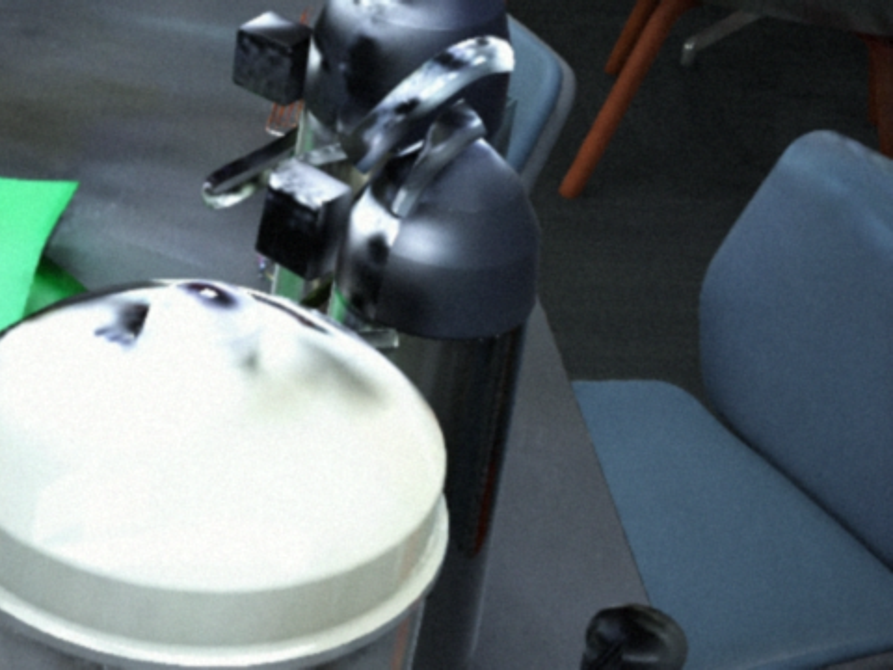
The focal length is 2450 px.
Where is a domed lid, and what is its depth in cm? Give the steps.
Location: (222, 495)
Opposite edges: (183, 279), (183, 664)
Size in pixels = 664 − 279 = 385 px
Physical size ≈ 16.0 cm
Distance from the camera = focal length × physical size ÷ size in pixels = 2450 × 16.0 ÷ 385 = 101.8 cm
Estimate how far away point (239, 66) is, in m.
1.596
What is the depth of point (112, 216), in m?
2.022
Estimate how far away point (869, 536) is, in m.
2.399
